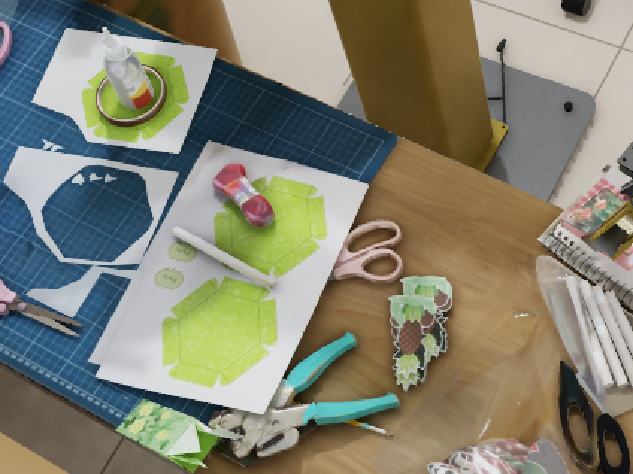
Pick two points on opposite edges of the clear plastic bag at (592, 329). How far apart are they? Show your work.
Actual size ~ 7.6 cm
Edge pixels: (564, 344), (628, 312)
Apparent size = sqrt((628 - 564)**2 + (344 - 312)**2) = 72 px
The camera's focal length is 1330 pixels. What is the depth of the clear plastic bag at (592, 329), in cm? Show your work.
Depth = focal length * actual size / apparent size = 1330 * 7.6 / 72 = 140.4 cm
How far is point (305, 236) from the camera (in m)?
1.51
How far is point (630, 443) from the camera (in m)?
1.37
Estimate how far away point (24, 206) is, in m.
1.58
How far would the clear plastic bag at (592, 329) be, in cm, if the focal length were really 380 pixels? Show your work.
Depth = focal length * actual size / apparent size = 380 * 7.6 / 72 = 40.1 cm
